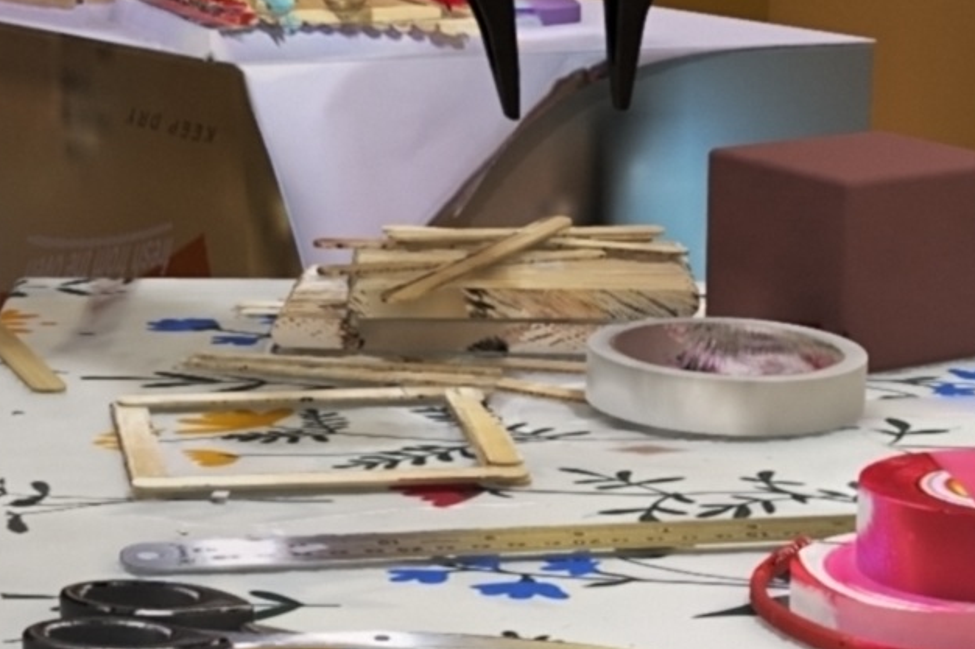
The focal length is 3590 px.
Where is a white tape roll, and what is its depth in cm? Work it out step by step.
Pixel: (718, 355)
Edges: (585, 368), (865, 383)
Size in pixels = √((865 − 585)² + (383 − 368)²) = 280 px
Real size ≈ 9.2 cm
Depth = focal length × real size / size in pixels = 3590 × 9.2 / 280 = 118.0 cm
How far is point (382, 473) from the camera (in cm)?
108.8
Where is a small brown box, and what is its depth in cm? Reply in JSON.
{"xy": [918, 256], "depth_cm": 124.8}
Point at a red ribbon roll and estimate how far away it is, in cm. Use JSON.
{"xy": [932, 511], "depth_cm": 94.1}
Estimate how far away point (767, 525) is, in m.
1.051
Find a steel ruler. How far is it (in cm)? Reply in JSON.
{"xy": [260, 550], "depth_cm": 101.2}
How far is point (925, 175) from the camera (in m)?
1.241
